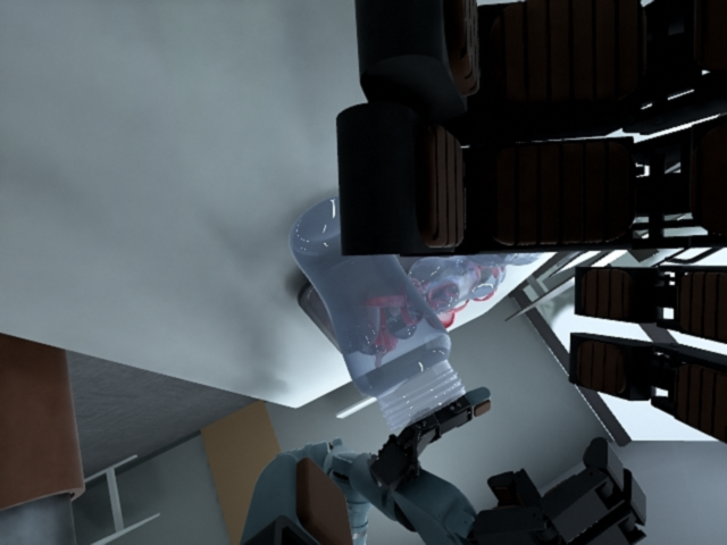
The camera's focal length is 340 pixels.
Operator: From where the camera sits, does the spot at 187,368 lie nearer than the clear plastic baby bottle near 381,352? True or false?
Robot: False
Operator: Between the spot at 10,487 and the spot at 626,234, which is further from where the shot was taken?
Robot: The spot at 10,487
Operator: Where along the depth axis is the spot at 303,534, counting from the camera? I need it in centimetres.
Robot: 7.1 cm
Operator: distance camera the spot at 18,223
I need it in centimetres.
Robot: 14.2 cm
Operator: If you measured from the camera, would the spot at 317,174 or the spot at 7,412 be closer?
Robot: The spot at 317,174
